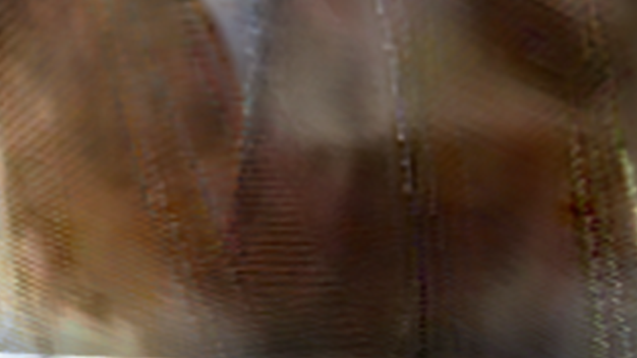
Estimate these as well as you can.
The image puts the point at (269, 314) at a depth of 11.3 cm.
The image puts the point at (436, 243) at a depth of 10.9 cm.
The image puts the point at (296, 35) at a depth of 10.0 cm.
